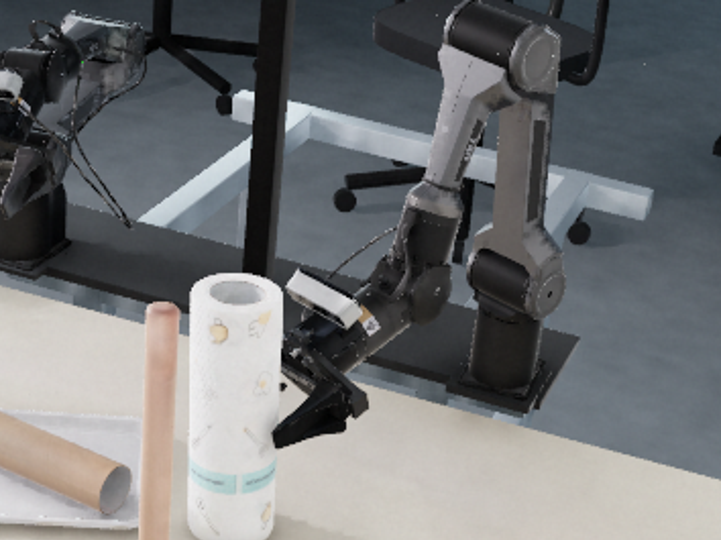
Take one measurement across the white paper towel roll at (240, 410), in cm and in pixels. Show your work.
Physical size ≈ 8.0 cm
Edge pixels: (189, 410), (278, 411)
Apparent size = √((278 - 189)² + (411 - 410)²) = 89 px
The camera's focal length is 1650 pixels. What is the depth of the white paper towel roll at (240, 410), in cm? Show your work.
Depth = focal length × physical size / apparent size = 1650 × 8.0 / 89 = 148.3 cm
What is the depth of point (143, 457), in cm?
130.5
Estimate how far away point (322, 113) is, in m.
2.509
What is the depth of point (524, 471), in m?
1.728
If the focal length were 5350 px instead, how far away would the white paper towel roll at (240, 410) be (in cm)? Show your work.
Depth = focal length × physical size / apparent size = 5350 × 8.0 / 89 = 480.9 cm
